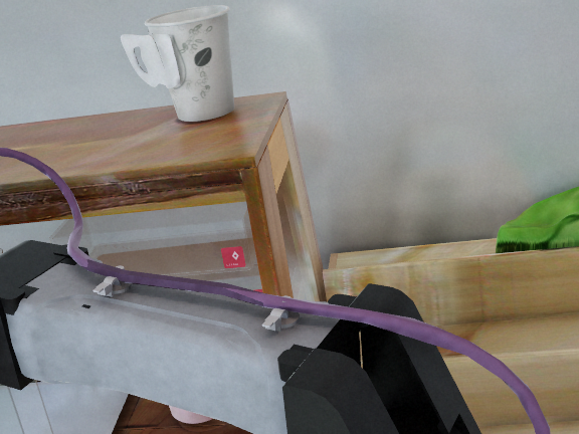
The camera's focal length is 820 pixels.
Depth check: which is nearer the camera, the white paper cup @ (192, 68) or the spot at pixel (519, 390)?
Options: the white paper cup @ (192, 68) | the spot at pixel (519, 390)
the spot at pixel (519, 390)
Which object has the greater depth, the spot at pixel (481, 263) or the spot at pixel (87, 207)?
Options: the spot at pixel (87, 207) | the spot at pixel (481, 263)
the spot at pixel (481, 263)
How far is the spot at pixel (340, 307) from the white paper cup @ (192, 68)?
Options: 27.7 cm | 40.1 cm
40.1 cm
